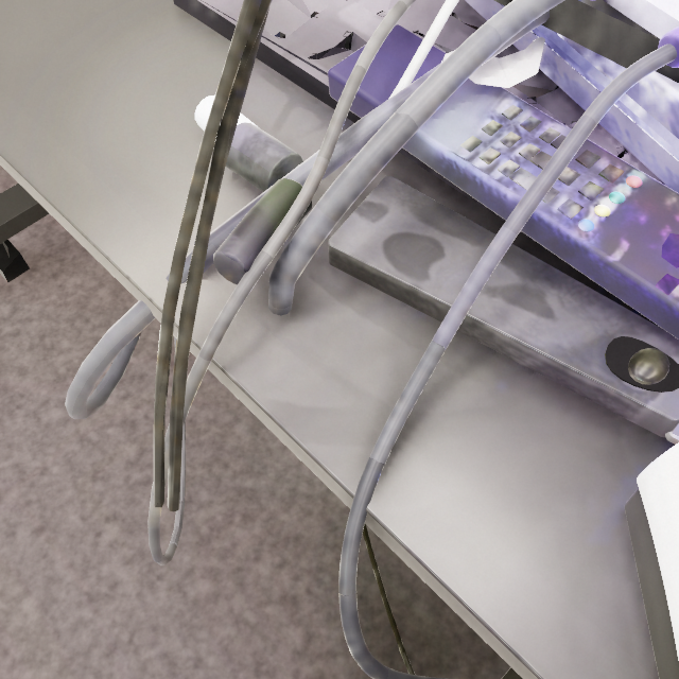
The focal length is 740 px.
(1) distance camera the spot at pixel 258,329
Answer in a sentence.
Solution: The spot at pixel 258,329 has a depth from the camera of 30.6 cm.
(2) Is it more than 10 cm from the camera to the spot at pixel 594,445?
Solution: yes
(3) Checking: how far is the spot at pixel 515,459 from my camera right now? Answer in a sentence.
Solution: By my estimate, the spot at pixel 515,459 is 27.1 cm from the camera.
(4) Which has the larger depth value, the spot at pixel 582,451 or the spot at pixel 320,560? Answer in a sentence.
Solution: For the spot at pixel 582,451 versus the spot at pixel 320,560, the deeper object is the spot at pixel 320,560.
(5) Can you tell if the spot at pixel 502,671 is closer to the camera than the spot at pixel 285,399?
Solution: no
(6) I'm wondering how far the spot at pixel 515,459 is from the spot at pixel 502,671. Answer in a sentence.
Solution: The direct distance between the spot at pixel 502,671 and the spot at pixel 515,459 works out to 73.2 cm.
